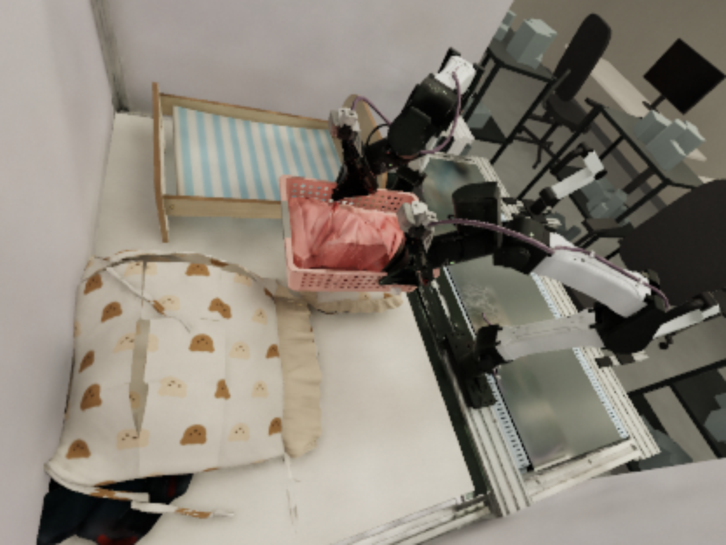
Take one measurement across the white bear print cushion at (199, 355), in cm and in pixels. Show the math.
Real size ≈ 46.3 cm
Endpoints: (170, 513), (217, 258)
Size in the image = √((217 − 170)² + (513 − 258)²) = 259 px
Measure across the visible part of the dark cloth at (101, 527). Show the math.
Real size ≈ 13.3 cm
Endpoints: (42, 512), (141, 538)
Size in the image = √((141 − 42)² + (538 − 512)²) = 102 px
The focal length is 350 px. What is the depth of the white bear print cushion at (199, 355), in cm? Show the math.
Depth = focal length × real size ÷ size in the image = 350 × 46.3 ÷ 259 = 62.6 cm
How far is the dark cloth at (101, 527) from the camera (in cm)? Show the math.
Depth = focal length × real size ÷ size in the image = 350 × 13.3 ÷ 102 = 45.6 cm
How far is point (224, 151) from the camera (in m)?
0.89
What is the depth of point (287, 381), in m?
0.70
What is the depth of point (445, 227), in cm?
119.7
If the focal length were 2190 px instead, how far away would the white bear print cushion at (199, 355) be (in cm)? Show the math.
Depth = focal length × real size ÷ size in the image = 2190 × 46.3 ÷ 259 = 391.5 cm
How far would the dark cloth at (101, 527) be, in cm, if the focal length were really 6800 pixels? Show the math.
Depth = focal length × real size ÷ size in the image = 6800 × 13.3 ÷ 102 = 886.7 cm
